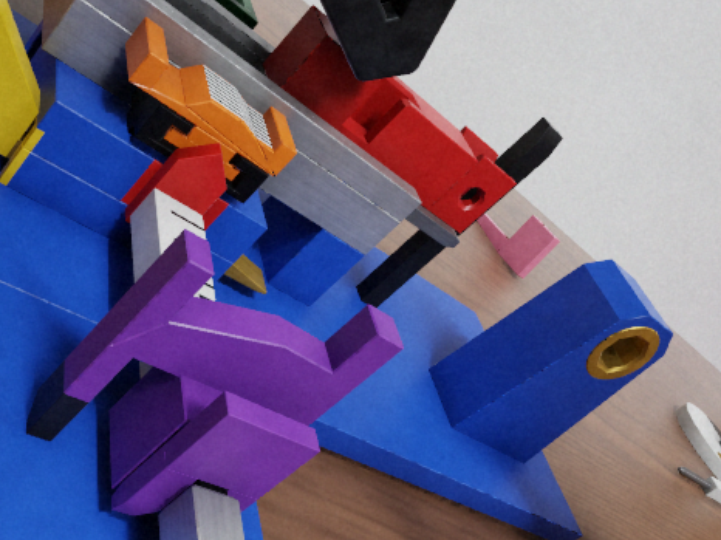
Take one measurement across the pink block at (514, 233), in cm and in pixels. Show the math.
Real size ≈ 3.2 cm
Endpoints: (497, 251), (533, 215)
Apparent size = √((533 − 497)² + (251 − 215)²) = 51 px
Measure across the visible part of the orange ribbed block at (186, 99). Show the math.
Real size ≈ 4.3 cm
Endpoints: (127, 57), (282, 168)
Apparent size = √((282 − 127)² + (168 − 57)²) = 191 px
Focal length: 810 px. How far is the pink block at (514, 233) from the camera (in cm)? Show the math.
Distance = focal length × real size ÷ apparent size = 810 × 3.2 ÷ 51 = 50.8 cm
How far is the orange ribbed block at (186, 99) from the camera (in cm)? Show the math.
Distance = focal length × real size ÷ apparent size = 810 × 4.3 ÷ 191 = 18.2 cm
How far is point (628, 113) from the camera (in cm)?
70.4
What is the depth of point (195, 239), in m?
0.126
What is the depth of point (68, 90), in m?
0.178
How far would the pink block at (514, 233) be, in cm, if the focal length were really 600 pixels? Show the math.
Distance = focal length × real size ÷ apparent size = 600 × 3.2 ÷ 51 = 37.6 cm
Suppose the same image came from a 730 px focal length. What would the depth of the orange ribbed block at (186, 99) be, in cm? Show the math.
Distance = focal length × real size ÷ apparent size = 730 × 4.3 ÷ 191 = 16.4 cm
